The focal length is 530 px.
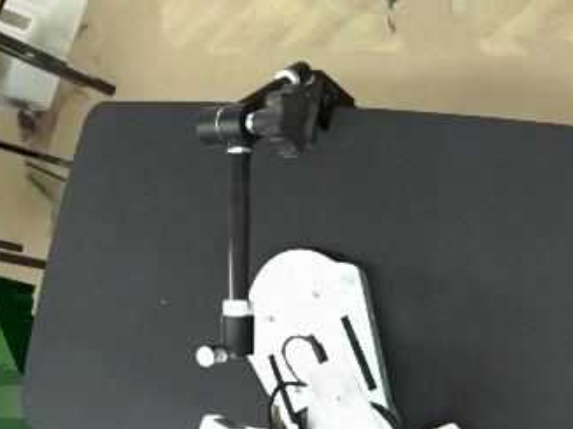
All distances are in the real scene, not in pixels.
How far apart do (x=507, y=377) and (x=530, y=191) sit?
20.7cm

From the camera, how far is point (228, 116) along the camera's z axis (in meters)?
0.484

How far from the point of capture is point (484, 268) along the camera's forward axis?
565 mm

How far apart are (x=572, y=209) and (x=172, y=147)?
621 mm

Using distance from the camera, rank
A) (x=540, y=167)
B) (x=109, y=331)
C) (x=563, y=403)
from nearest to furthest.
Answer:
(x=563, y=403) < (x=540, y=167) < (x=109, y=331)

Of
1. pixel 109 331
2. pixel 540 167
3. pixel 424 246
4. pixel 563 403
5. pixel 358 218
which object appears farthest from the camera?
pixel 109 331

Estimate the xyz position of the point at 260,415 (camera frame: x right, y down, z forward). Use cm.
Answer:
(-3.5, 27.0, 67.8)

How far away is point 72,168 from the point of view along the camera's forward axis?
102.7 cm

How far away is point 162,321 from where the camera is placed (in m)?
0.806

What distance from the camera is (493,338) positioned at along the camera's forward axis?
1.781 ft

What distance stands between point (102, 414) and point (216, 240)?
1.247 ft

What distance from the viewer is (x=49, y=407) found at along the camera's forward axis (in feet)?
3.037

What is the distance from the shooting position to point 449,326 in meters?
0.573

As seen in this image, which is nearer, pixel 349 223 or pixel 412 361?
pixel 412 361

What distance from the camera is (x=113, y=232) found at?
0.913 metres

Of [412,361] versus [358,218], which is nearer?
[412,361]

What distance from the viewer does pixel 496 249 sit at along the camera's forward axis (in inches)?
22.12

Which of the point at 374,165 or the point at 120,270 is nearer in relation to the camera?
the point at 374,165

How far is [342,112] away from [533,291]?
0.342m

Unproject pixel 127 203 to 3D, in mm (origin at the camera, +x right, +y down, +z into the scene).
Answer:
(-280, -18, 908)

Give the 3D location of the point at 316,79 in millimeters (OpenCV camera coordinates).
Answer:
(40, -181, 697)

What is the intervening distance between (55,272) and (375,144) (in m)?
0.690

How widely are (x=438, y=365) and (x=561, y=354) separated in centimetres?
14.0
